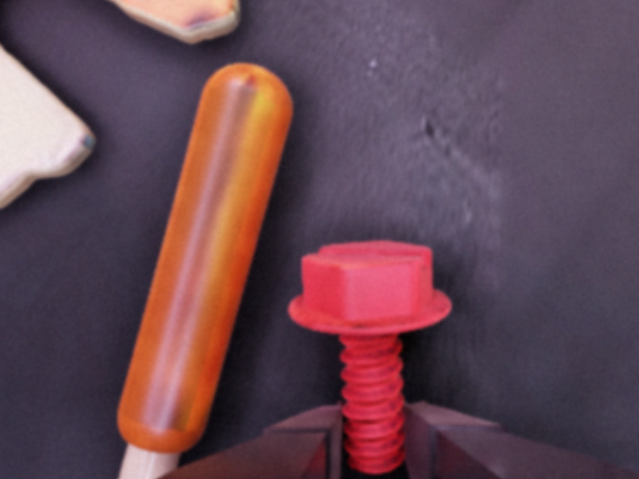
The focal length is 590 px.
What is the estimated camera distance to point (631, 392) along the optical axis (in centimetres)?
13.8

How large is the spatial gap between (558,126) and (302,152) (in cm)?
6.5

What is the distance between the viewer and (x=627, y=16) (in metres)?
0.149

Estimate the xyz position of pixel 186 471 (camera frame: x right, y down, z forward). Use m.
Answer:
(-0.018, 0.032, 0.081)

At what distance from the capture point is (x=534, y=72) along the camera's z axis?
0.486ft

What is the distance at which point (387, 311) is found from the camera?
0.370ft

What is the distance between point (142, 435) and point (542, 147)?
115mm

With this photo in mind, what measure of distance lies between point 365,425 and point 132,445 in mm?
50

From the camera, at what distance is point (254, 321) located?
0.143 meters

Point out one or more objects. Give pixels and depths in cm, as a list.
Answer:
- screwdriver [171,372]: 12.2 cm

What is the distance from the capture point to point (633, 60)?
5.83 inches

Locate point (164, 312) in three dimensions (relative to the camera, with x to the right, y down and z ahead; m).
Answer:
(-0.032, 0.015, 0.124)

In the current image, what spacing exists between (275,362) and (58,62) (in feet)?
0.305

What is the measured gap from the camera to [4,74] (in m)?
0.142

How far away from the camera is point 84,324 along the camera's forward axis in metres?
0.144
